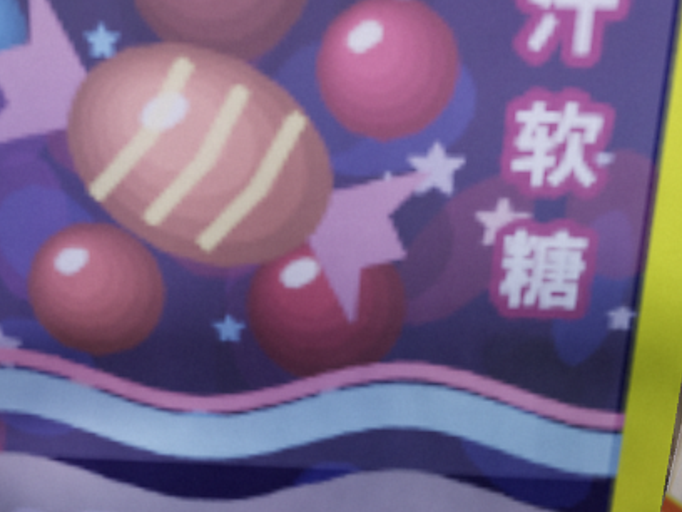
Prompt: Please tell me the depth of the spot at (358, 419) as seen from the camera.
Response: 8 centimetres

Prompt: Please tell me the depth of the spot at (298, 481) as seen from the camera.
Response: 8 centimetres

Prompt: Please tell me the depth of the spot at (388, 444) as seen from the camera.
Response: 8 centimetres

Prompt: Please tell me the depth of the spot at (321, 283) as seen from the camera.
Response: 8 centimetres

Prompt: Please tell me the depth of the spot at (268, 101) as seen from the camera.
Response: 7 centimetres

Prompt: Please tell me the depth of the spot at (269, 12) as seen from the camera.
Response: 7 centimetres

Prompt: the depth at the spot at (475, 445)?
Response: 8 centimetres

